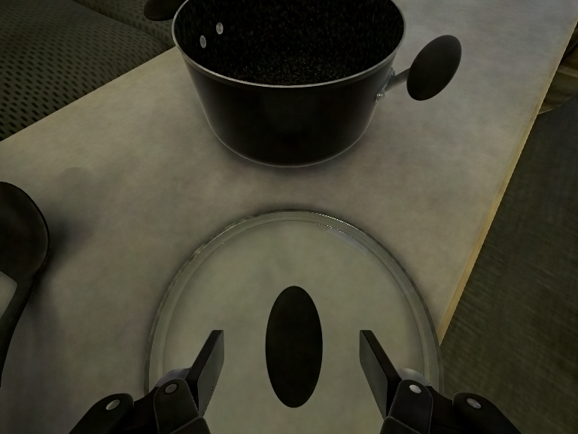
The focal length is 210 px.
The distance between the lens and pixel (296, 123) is 19.3 cm.
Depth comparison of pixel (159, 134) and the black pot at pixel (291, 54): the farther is the black pot at pixel (291, 54).
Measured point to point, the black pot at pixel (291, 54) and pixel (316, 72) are 4.8 cm apart.
